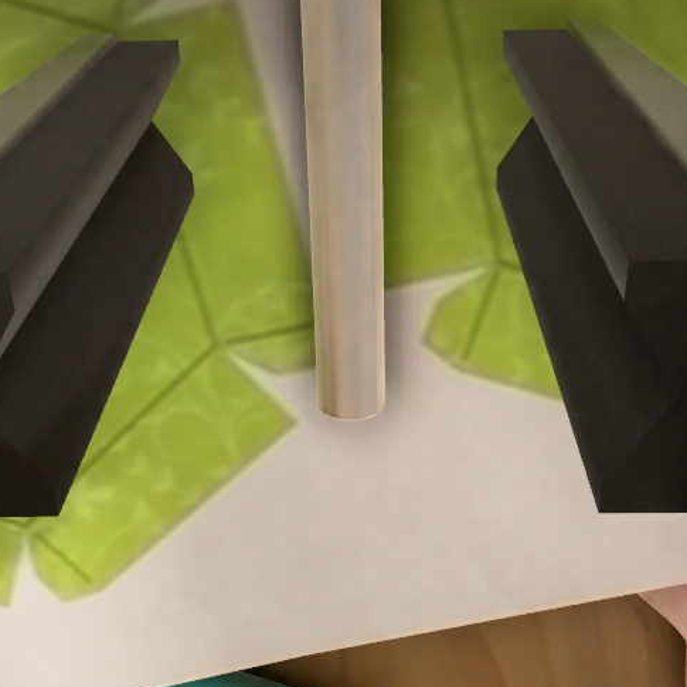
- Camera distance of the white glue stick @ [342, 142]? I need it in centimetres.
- 14.1 cm
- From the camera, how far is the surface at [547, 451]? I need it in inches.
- 6.8 in
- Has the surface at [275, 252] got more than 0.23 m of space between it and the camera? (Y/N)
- N
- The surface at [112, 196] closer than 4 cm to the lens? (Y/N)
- N
